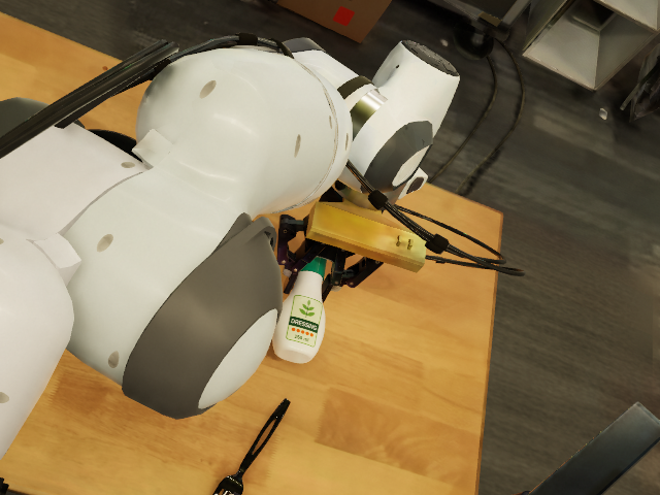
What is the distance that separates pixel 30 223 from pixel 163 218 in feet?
0.216

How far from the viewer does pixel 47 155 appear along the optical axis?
0.431 m

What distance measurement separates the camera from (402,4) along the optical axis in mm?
2535

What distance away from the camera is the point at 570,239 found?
92.69 inches

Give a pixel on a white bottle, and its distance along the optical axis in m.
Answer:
(293, 347), 0.956 m

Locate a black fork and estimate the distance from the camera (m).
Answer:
[237,489], 0.936 m

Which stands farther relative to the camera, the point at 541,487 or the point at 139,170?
the point at 541,487

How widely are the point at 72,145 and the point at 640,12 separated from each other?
7.611 feet

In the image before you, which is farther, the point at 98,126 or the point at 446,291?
the point at 446,291

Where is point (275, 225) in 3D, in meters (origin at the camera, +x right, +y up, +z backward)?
(-0.076, 0.031, -1.131)

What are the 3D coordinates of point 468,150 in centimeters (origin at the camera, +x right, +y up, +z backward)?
(40.5, 28.4, -236.4)

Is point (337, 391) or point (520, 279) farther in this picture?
point (520, 279)

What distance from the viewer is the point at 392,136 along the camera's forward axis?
29.77 inches

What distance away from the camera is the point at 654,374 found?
2244 mm

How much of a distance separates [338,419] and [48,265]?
70.3cm

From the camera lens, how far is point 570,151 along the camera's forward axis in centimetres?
252.0

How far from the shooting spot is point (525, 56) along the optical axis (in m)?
2.605

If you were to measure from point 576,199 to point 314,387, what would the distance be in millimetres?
1621

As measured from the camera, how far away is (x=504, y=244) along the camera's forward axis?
7.397ft
